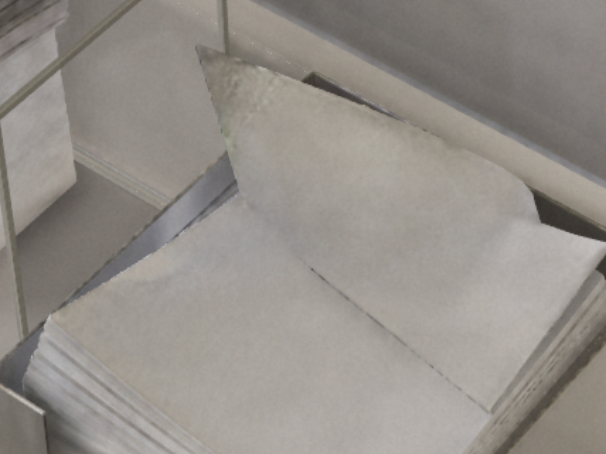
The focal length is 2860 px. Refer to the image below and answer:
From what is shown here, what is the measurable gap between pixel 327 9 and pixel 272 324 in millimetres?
139

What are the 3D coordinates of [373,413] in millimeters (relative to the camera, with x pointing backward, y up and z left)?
(-812, -53, -20)

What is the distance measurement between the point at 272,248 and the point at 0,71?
15.5cm

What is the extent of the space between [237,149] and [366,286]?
6.3 cm

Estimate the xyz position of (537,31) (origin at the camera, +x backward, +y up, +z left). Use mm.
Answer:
(-869, 59, -71)

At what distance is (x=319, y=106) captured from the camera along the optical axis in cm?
87.2

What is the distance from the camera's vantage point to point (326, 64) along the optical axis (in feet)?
3.064

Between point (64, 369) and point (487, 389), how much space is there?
0.401 ft

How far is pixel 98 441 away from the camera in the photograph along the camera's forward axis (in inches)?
32.84

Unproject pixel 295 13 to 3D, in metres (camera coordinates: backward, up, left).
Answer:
(-0.943, 0.071, 0.003)

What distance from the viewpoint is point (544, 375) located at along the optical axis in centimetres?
82.6

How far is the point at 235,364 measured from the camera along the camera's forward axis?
82.3 centimetres

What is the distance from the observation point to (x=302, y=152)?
2.847 ft

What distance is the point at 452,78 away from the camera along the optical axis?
911 millimetres

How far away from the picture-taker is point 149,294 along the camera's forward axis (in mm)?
835

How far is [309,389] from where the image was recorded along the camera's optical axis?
2.685 feet
